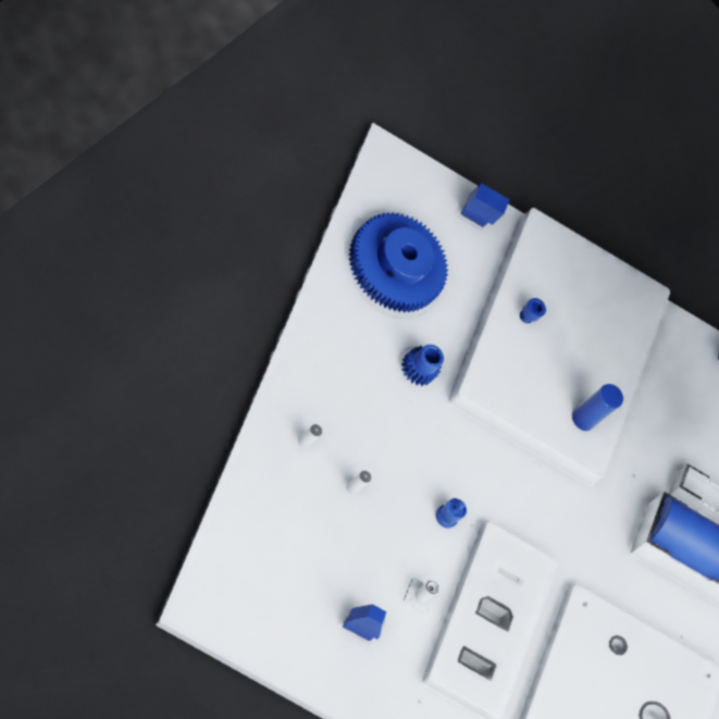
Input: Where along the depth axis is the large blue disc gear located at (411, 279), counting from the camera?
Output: 240 cm
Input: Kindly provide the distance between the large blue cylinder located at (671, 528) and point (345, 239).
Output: 27 cm
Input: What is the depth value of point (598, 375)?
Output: 243 cm
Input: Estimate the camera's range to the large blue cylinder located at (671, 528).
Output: 239 cm
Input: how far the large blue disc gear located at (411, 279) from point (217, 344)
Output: 13 cm
